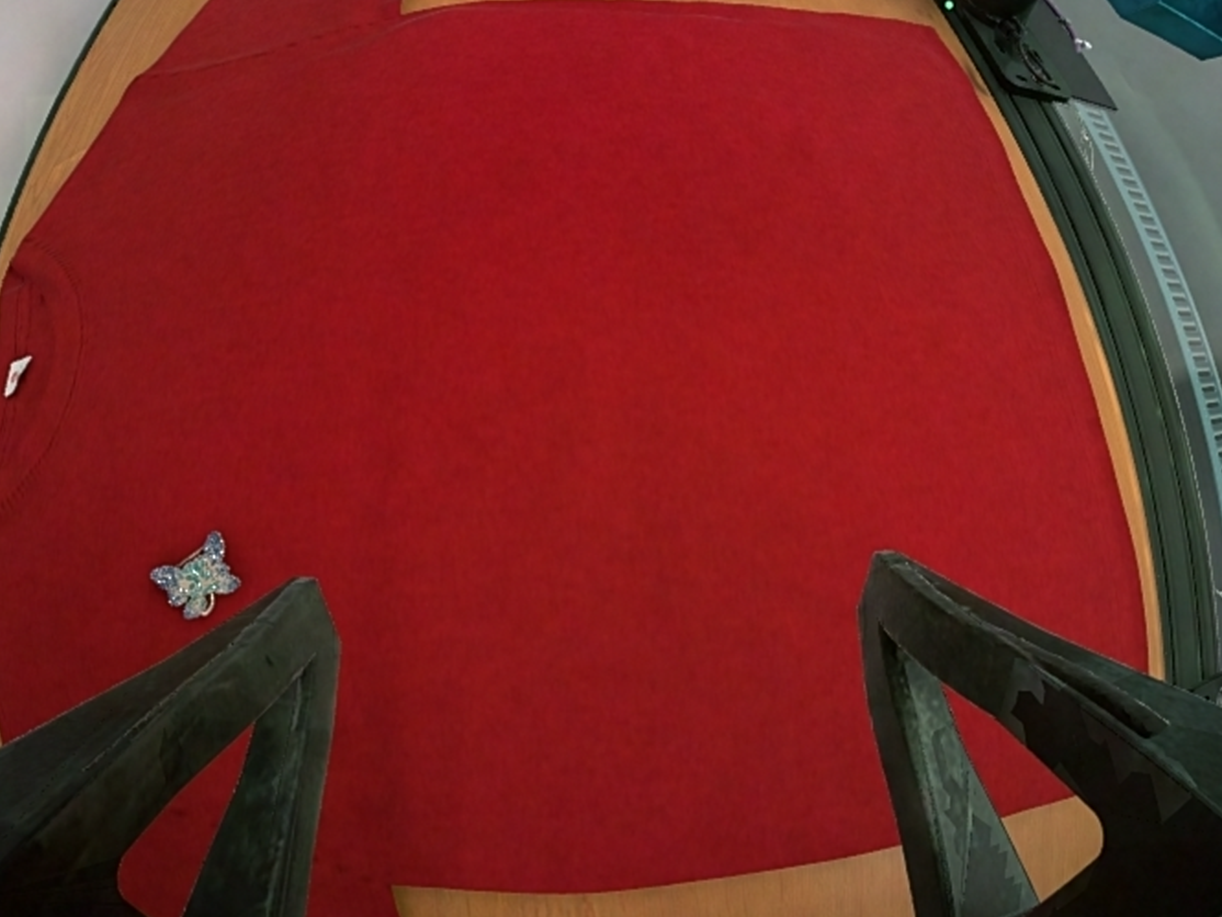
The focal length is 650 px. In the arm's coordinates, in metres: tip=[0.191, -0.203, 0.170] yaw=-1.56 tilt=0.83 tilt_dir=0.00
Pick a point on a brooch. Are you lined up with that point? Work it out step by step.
Brooch: pixel (192, 577)
Going straight down, the gripper lands at: (585, 624)
Gap right in the image ~ -0.170 m
Gap up in the image ~ 0.017 m
Image right, in the arm's axes = (cos(yaw), sin(yaw)) = (cos(-1.56), sin(-1.56)) = (0.011, -1.000)
Image up, in the arm's axes = (-sin(yaw), cos(yaw)) = (1.000, 0.011)
Move = gap right * image right + gap up * image up = -0.170 * (0.011, -1.000) + 0.017 * (1.000, 0.011) = (0.015, 0.170) m
Goal = tip + move = (0.191, -0.203) + (0.015, 0.170) = (0.206, -0.033) m
Length of the move = sqrt(0.015**2 + 0.170**2) = 0.171 m
Lined up (within 0.02 m)? 0.171 >= 0.02, so no
